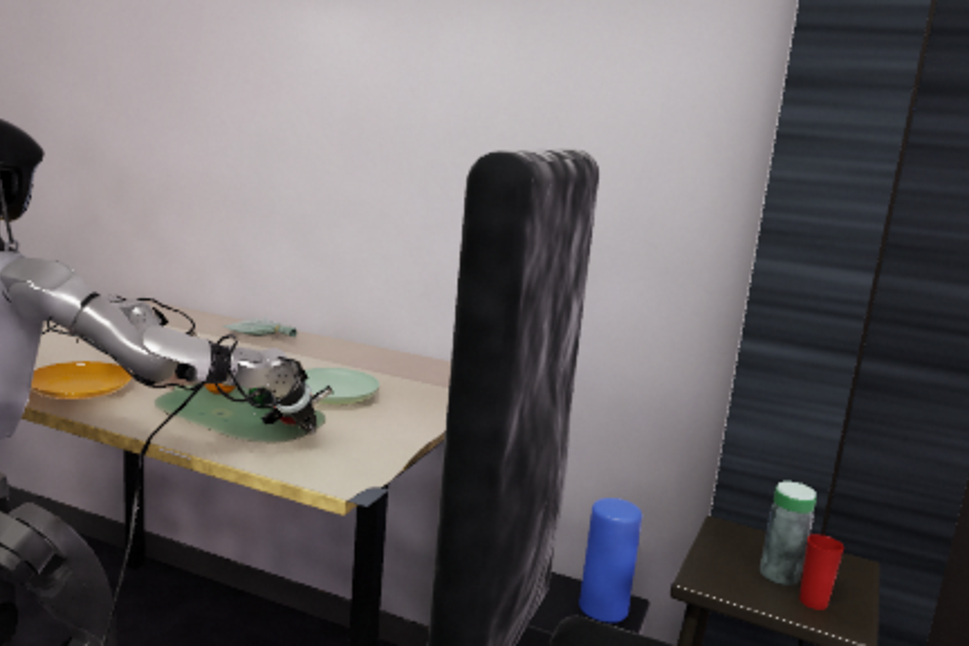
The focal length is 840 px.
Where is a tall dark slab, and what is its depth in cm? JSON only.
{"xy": [541, 290], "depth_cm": 112.5}
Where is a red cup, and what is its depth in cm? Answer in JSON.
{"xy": [817, 579], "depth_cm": 138.3}
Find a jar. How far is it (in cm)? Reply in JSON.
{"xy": [788, 541], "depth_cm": 144.2}
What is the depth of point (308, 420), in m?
1.422
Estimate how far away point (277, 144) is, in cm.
208.4
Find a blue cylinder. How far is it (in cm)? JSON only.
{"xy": [606, 514], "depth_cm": 171.4}
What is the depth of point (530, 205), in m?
1.017
